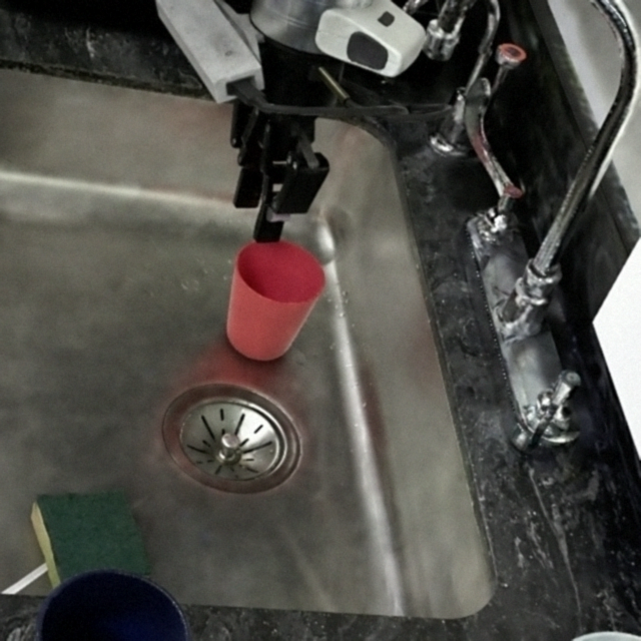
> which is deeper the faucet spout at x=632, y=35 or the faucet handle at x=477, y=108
the faucet handle
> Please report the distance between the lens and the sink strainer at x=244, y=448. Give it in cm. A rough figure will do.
around 117 cm
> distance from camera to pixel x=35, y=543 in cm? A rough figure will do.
around 102 cm
